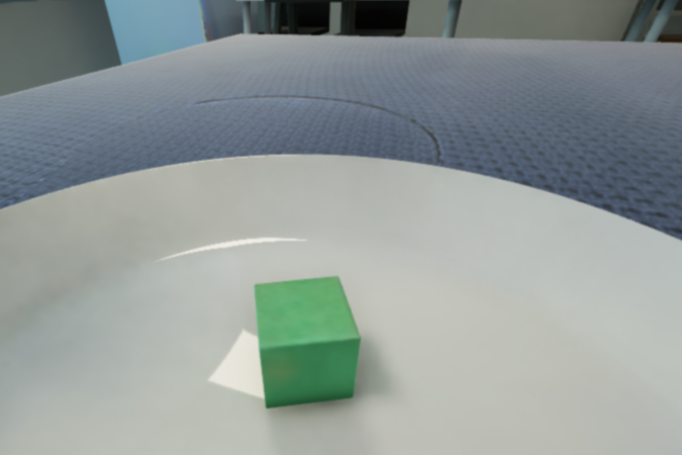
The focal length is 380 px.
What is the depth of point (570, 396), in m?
0.09
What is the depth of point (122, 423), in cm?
8.3
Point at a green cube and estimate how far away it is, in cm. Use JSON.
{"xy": [309, 372], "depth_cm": 7.8}
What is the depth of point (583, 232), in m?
0.12
